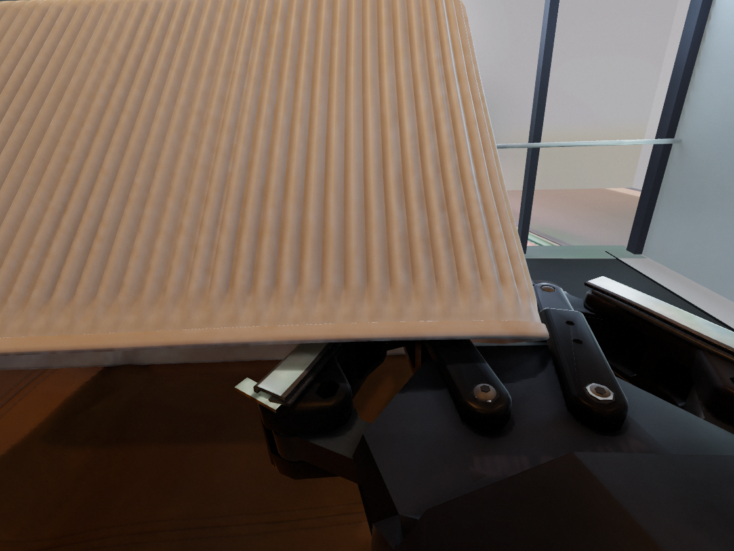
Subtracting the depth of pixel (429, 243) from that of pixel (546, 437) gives -21 mm.
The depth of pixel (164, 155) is 103 mm.
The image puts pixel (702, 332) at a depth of 80 mm.
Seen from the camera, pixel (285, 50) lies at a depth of 115 mm.
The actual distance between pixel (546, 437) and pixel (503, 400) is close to 11 mm.
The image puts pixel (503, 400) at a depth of 67 mm.
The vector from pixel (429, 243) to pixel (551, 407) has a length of 50 mm.
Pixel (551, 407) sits 71 mm from the camera.
